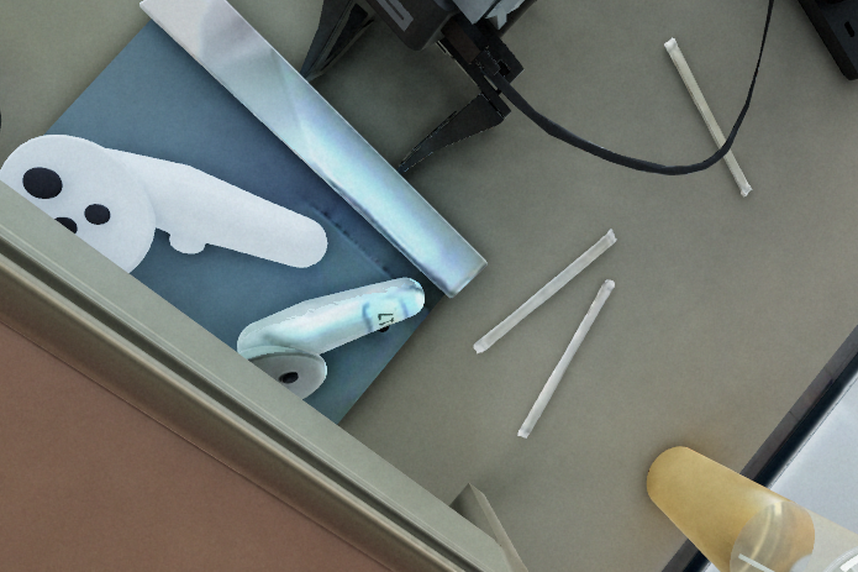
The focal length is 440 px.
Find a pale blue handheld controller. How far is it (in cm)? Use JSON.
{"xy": [291, 365], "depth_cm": 26.1}
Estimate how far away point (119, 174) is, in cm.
22.6
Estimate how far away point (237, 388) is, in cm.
19.5
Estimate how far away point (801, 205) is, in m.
0.402
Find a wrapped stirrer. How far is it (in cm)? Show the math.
Location: (484, 340)
Endpoints: (476, 350), (613, 234)
Size in the image = √((613 - 476)² + (350 - 234)²) = 180 px
Real size ≈ 14.4 cm
Depth = focal length × real size / size in the image = 440 × 14.4 / 180 = 35.2 cm
